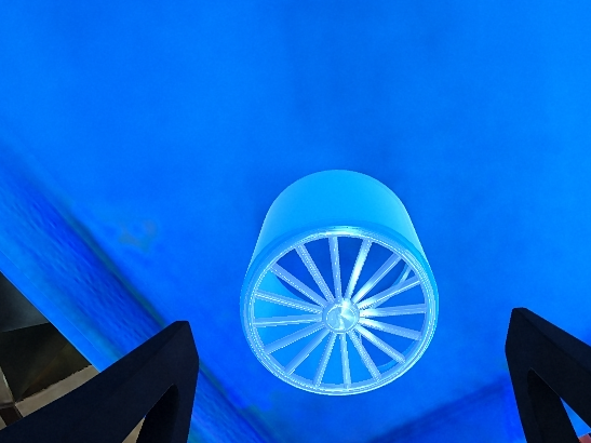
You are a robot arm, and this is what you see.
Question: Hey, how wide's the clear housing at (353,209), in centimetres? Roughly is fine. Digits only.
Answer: 5

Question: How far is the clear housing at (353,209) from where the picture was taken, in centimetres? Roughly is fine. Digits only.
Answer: 13

